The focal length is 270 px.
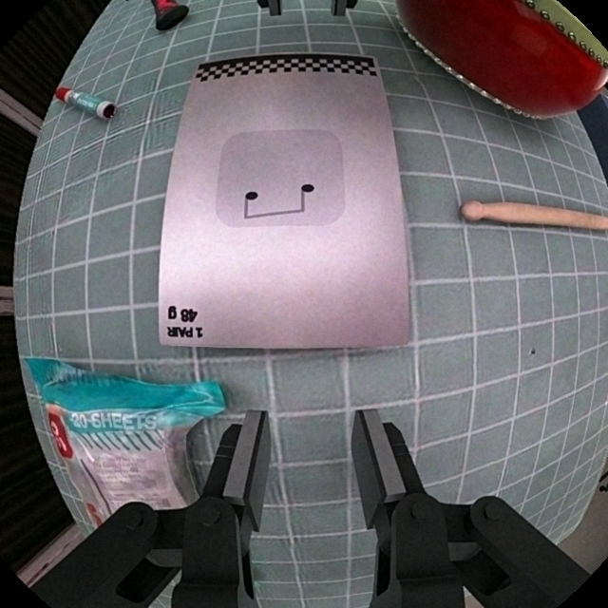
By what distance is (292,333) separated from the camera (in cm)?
11.5

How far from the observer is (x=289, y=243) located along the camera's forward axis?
0.377ft

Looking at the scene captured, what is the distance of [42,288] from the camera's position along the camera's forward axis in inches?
6.36

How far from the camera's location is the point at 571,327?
0.528 feet

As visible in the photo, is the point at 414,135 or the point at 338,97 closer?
the point at 338,97

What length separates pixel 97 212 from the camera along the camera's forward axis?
0.162 metres

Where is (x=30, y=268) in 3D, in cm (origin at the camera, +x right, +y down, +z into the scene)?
(-25.5, -3.3, 16.1)

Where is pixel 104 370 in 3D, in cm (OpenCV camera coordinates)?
(-14.8, 5.0, 16.1)

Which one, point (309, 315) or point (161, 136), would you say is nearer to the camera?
point (309, 315)

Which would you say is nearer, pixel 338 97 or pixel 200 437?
pixel 338 97

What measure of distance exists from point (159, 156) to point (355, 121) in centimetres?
14.3

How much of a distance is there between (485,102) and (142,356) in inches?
14.07

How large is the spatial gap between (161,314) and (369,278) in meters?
0.096

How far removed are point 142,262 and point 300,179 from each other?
12.2 cm

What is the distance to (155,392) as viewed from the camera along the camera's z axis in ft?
0.449

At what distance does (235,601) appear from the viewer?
25mm

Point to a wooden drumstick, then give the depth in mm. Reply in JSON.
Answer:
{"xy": [594, 220], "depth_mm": 149}

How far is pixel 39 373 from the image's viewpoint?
13.1 centimetres
